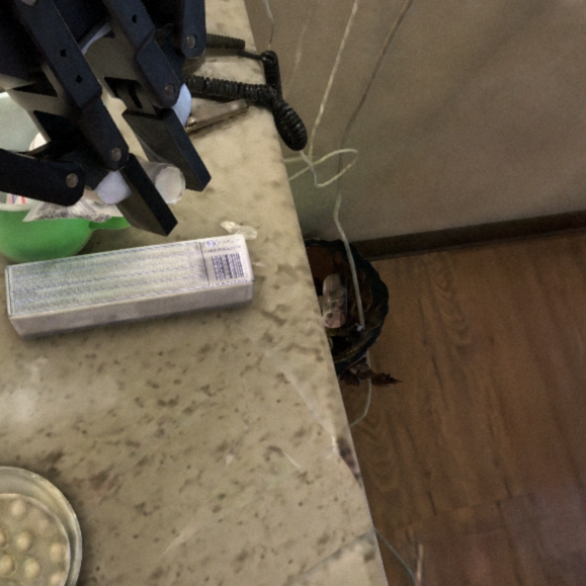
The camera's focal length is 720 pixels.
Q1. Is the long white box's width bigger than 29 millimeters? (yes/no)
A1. yes

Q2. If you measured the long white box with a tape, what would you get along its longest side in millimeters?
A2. approximately 144 millimeters

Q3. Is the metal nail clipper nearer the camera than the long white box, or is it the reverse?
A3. the long white box

